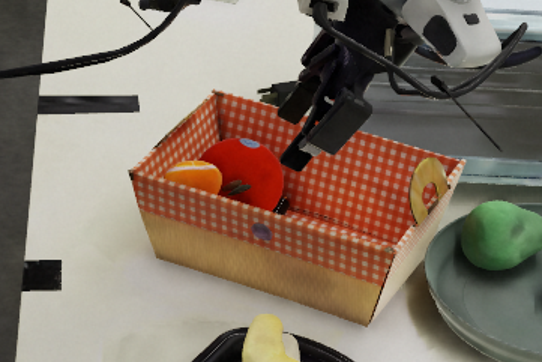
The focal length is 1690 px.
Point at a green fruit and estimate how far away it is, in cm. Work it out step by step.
Position in the image: (491, 250)
Endpoints: (464, 222), (537, 252)
Span in pixels = sqrt((537 - 464)^2 + (252 - 222)^2) = 79 px
Real span: about 7.4 cm
Depth = focal length * real span / span in pixels = 1690 * 7.4 / 79 = 158.3 cm
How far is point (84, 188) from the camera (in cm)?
169.6
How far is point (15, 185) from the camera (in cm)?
316.2
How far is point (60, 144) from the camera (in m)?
1.77
